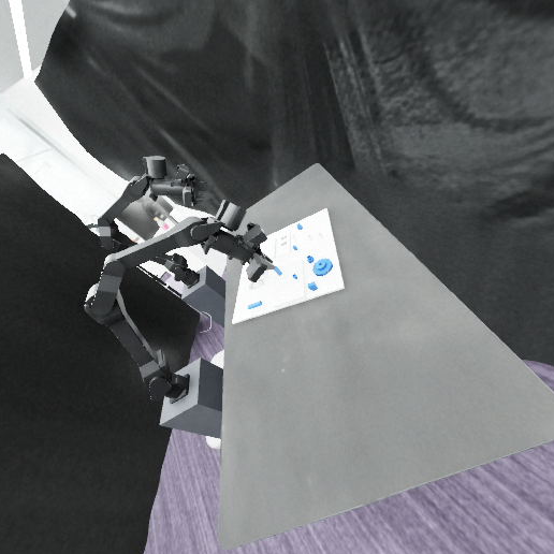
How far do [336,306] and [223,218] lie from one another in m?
0.367

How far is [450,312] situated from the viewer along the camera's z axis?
45.6 centimetres

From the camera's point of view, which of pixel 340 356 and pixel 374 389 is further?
pixel 340 356

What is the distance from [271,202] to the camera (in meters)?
1.179

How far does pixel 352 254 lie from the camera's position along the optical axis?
2.225 feet

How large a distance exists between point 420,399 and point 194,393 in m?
0.580

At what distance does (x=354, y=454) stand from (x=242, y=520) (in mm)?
243

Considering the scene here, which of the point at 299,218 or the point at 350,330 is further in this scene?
the point at 299,218

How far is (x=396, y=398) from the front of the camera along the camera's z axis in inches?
16.96

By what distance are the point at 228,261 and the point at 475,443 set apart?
0.925m

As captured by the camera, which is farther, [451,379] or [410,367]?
[410,367]

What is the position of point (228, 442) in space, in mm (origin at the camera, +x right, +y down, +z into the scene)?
(-109, 372, 565)

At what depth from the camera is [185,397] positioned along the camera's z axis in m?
0.721

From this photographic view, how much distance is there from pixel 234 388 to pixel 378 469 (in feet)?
1.207

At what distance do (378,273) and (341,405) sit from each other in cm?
31.7

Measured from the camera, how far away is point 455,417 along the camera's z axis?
1.230ft

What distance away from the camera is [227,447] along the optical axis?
1.838ft

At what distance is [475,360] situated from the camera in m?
0.398

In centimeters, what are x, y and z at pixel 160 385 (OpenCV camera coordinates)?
(-30.9, 28.7, 65.9)

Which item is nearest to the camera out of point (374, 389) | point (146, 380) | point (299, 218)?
point (374, 389)

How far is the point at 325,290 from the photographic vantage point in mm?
648

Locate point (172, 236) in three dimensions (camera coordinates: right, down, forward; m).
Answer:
(-0.240, -0.094, 0.537)

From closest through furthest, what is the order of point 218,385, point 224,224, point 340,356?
1. point 340,356
2. point 224,224
3. point 218,385
